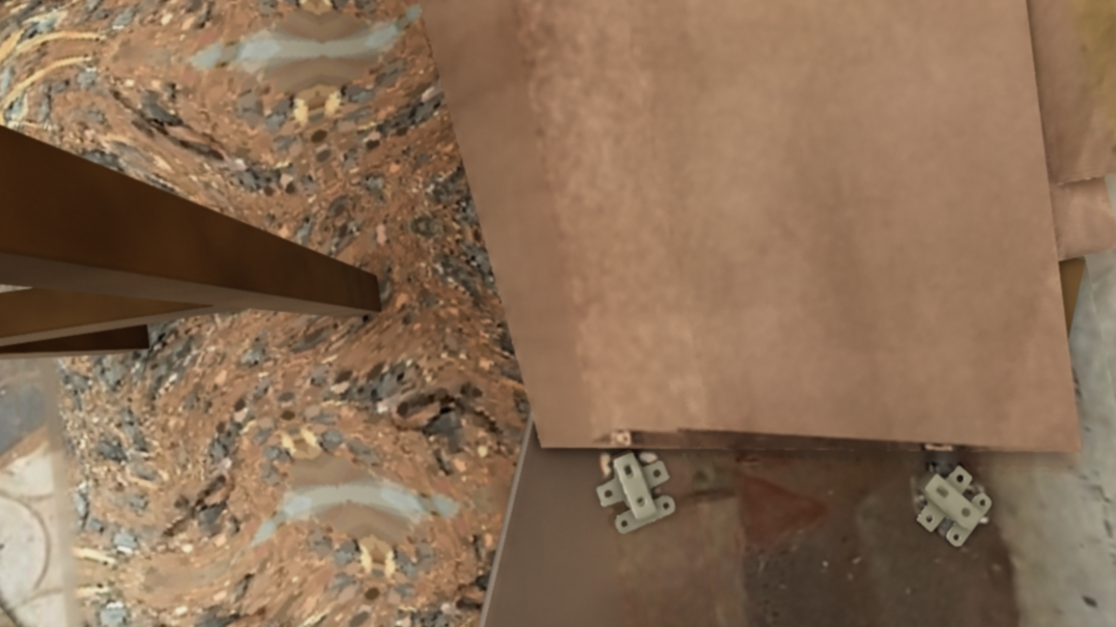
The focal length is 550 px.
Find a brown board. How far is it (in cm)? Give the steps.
Location: (655, 273)
Endpoints: (489, 257), (1048, 187)
Size in pixels = sqrt((1048 - 489)^2 + (257 - 187)^2) = 563 px
Real size ≈ 43.1 cm
Depth = focal length * real size / size in pixels = 550 * 43.1 / 563 = 42.1 cm
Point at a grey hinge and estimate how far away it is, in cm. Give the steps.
Location: (641, 506)
Endpoints: (619, 453), (649, 523)
Size in pixels = sqrt((649 - 619)^2 + (523 - 453)^2) = 76 px
Real size ≈ 6.1 cm
Depth = focal length * real size / size in pixels = 550 * 6.1 / 76 = 44.1 cm
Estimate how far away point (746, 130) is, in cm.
42.3
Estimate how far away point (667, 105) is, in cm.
42.5
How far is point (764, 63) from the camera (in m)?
0.424
